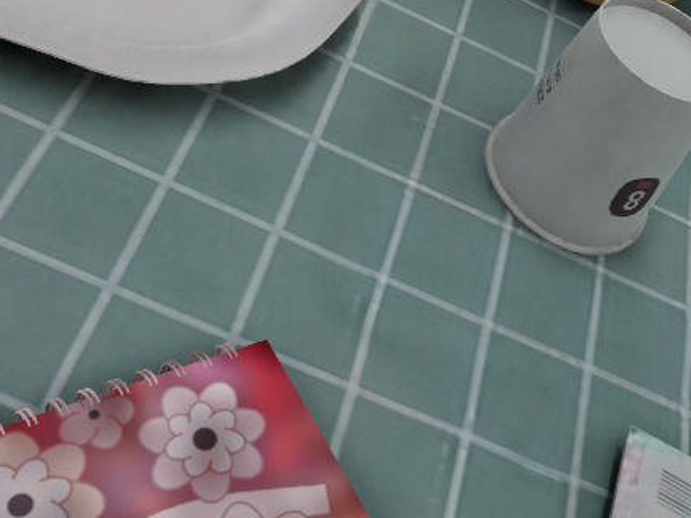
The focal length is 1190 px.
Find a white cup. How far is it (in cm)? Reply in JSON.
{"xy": [622, 74], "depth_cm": 40.3}
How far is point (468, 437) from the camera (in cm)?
37.2
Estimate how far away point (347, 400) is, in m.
0.36
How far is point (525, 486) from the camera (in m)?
0.37
